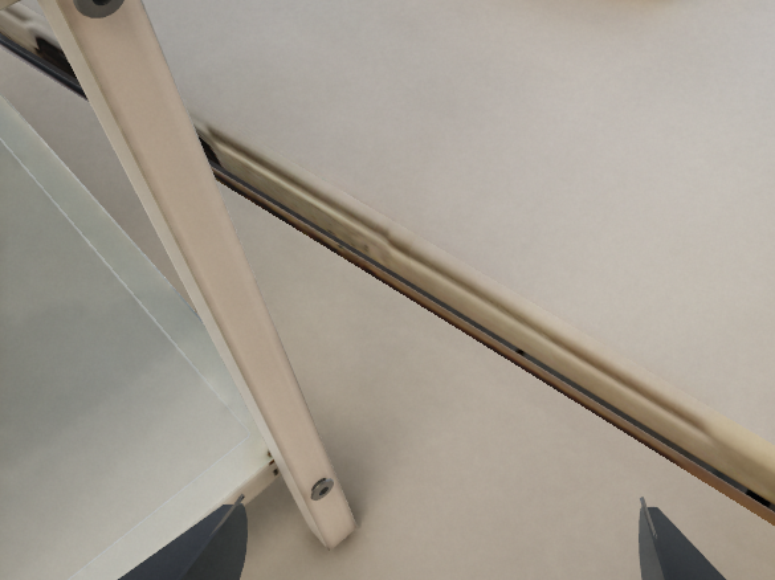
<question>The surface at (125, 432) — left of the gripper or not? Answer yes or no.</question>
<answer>Yes</answer>
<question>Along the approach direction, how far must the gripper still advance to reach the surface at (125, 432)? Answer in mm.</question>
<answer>273 mm</answer>
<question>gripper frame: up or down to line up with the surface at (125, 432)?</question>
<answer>Down</answer>
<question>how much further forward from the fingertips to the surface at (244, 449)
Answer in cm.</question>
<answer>26.5 cm</answer>
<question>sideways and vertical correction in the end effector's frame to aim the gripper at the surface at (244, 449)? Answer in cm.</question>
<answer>9.7 cm left, 13.5 cm down</answer>
